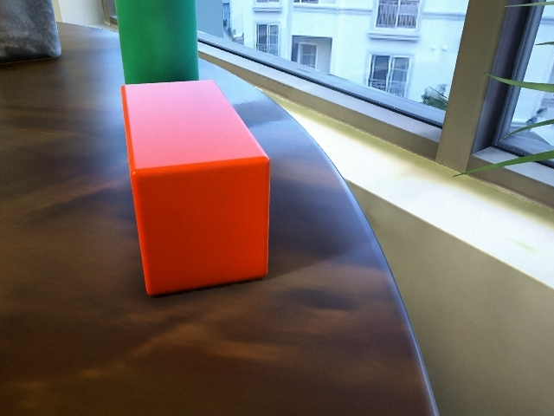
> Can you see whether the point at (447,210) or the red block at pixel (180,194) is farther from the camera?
the point at (447,210)
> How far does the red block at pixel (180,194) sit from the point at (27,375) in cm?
4.4 cm
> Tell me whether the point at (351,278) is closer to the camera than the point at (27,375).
nope
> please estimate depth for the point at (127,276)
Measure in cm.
11.2 cm
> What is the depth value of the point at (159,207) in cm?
9.5 cm
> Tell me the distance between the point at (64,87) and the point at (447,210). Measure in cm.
43.4 cm
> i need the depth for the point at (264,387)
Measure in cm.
8.6 cm
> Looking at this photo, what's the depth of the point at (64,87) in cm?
23.7 cm
